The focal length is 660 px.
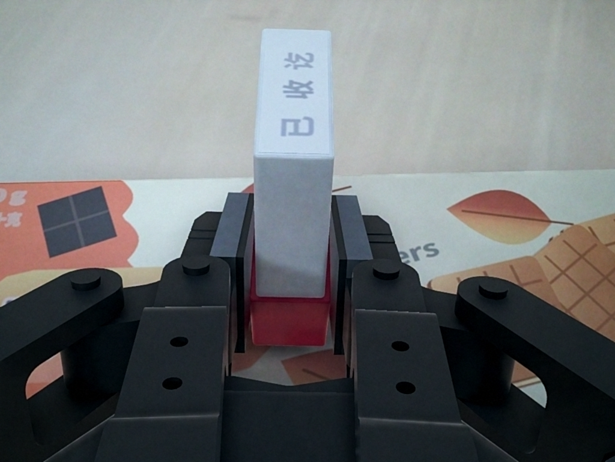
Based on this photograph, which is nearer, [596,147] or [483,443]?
[483,443]

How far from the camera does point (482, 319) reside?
4.30 inches

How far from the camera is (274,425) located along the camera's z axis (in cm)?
8.4

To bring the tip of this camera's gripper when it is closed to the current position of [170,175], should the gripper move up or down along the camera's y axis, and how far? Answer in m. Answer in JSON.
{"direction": "up", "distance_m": 0.024}

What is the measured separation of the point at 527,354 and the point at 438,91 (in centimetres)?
20.9

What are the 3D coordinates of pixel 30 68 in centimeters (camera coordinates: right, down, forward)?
(-12.2, -7.2, 29.2)

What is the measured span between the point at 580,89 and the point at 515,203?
0.14 meters

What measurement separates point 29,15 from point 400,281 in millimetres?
268

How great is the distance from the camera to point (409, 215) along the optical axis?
0.613ft

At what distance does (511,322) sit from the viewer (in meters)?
0.11

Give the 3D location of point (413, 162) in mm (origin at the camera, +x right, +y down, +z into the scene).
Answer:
(43, -28, 269)

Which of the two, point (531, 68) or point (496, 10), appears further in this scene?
point (496, 10)

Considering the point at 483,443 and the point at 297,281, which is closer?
the point at 483,443

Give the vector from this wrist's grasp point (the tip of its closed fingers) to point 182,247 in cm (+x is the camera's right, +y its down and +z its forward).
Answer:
(-3.0, 0.2, 2.1)

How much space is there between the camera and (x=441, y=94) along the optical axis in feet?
0.96

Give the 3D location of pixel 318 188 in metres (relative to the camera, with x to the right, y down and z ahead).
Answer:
(0.002, -0.007, 0.115)

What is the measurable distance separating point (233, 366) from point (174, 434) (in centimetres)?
9.1

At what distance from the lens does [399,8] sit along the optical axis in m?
0.32

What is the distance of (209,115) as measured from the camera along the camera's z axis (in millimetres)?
279

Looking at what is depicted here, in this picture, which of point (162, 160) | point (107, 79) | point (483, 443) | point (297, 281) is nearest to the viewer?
point (483, 443)

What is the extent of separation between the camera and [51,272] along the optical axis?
0.17 metres

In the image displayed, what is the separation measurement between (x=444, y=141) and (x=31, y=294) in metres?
0.20

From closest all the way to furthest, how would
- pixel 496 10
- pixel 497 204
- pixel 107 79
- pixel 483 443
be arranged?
pixel 483 443
pixel 497 204
pixel 107 79
pixel 496 10

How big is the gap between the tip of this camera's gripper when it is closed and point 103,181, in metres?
0.07

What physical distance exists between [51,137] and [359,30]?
147mm

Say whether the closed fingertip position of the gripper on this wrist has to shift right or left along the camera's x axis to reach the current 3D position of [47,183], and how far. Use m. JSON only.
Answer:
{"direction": "left", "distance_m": 0.070}

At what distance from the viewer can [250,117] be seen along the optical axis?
28.0cm
